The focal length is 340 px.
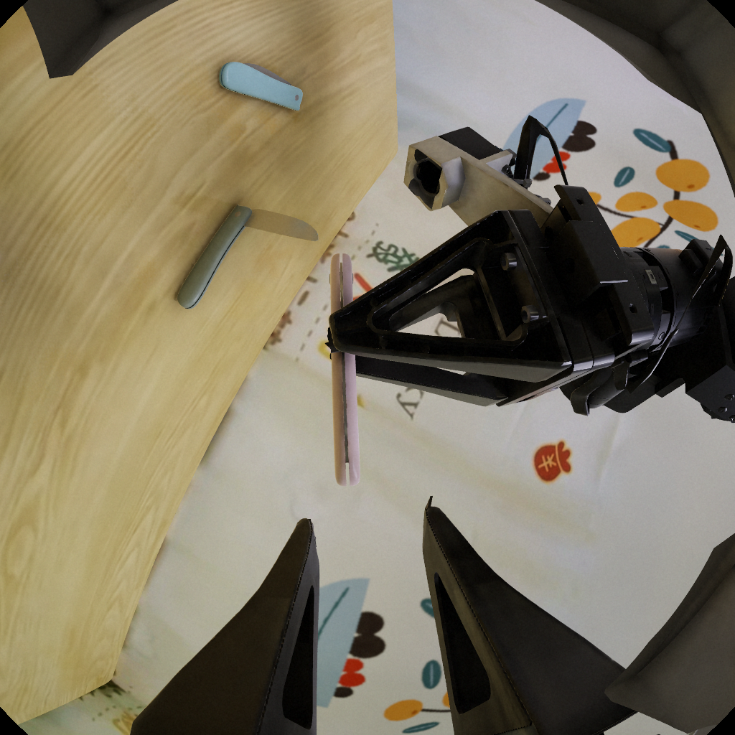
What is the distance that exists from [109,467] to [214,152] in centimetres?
25.2

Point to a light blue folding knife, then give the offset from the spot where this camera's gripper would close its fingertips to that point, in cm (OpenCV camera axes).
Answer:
[239,80], offset (-8.5, -23.8, 6.6)

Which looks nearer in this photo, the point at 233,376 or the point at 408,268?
the point at 408,268

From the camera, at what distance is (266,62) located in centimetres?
17.8

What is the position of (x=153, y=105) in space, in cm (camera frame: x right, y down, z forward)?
(-12.2, -15.0, 13.0)

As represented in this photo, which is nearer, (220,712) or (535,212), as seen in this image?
(220,712)

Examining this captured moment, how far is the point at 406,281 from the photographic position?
11.8cm

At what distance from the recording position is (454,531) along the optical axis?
0.258 ft

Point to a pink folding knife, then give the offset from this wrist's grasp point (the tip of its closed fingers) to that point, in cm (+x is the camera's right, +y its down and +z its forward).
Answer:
[348, 413], offset (-0.7, -3.2, 2.0)

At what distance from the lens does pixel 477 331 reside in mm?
151

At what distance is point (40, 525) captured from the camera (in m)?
0.15

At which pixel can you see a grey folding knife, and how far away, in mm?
[194, 283], 222 mm

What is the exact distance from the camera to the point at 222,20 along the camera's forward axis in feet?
0.41

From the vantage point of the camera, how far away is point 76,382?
16.6cm

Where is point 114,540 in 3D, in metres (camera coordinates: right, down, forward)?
(-0.239, 0.163, 0.236)

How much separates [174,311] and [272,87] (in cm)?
18.5

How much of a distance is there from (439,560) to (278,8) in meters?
0.33

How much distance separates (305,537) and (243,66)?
26.4 cm

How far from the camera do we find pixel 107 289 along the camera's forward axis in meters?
0.17

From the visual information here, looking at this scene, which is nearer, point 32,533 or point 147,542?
point 32,533
